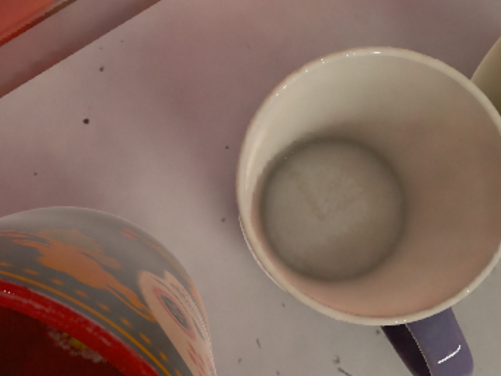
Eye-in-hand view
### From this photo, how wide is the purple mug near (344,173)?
0.086 m

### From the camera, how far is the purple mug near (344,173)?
0.234 m

